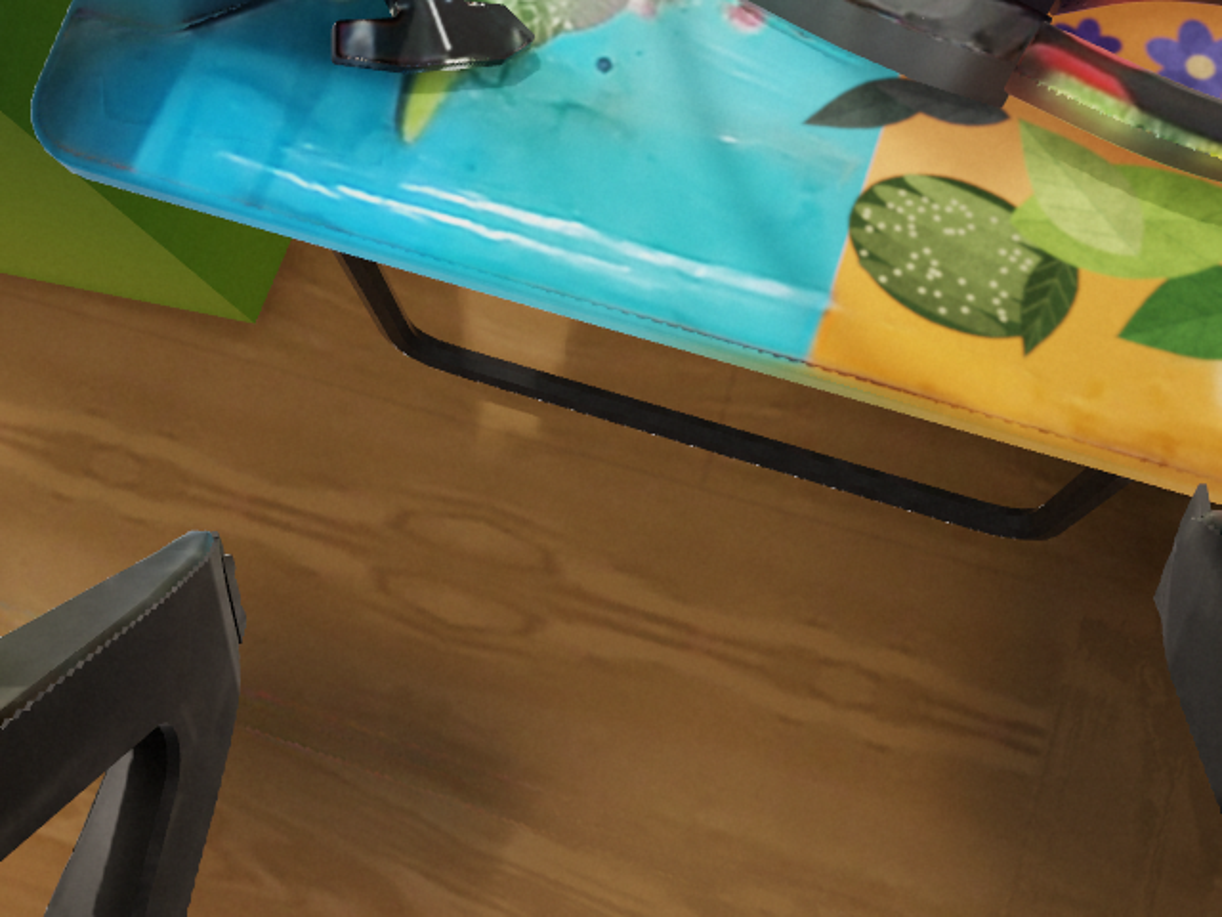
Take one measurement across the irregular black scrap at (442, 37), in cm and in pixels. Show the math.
Physical size ≈ 5.5 cm
Edges: (332, 37), (534, 37)
Size in pixels = 534 − 332 = 202 px
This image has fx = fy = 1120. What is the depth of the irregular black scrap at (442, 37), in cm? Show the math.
Distance from the camera = focal length × physical size ÷ size in pixels = 1120 × 5.5 ÷ 202 = 30.5 cm
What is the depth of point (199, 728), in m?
0.097
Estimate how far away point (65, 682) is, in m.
0.074
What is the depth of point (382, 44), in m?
0.303
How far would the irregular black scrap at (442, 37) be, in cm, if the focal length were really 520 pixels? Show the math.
Distance from the camera = focal length × physical size ÷ size in pixels = 520 × 5.5 ÷ 202 = 14.2 cm
